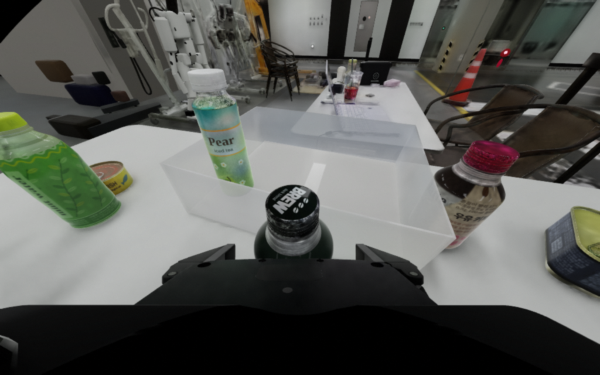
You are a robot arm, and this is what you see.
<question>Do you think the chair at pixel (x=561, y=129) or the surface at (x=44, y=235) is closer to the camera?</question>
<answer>the surface at (x=44, y=235)</answer>
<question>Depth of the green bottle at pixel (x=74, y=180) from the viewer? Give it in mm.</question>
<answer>232 millimeters</answer>
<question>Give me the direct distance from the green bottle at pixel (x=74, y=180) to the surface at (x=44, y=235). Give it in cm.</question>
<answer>10.9 centimeters</answer>
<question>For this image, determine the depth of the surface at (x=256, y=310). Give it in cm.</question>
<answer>1.5 centimeters</answer>
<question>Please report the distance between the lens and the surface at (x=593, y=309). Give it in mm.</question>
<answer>190 millimeters</answer>
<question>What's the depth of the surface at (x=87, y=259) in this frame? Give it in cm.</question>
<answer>23.0 centimeters</answer>
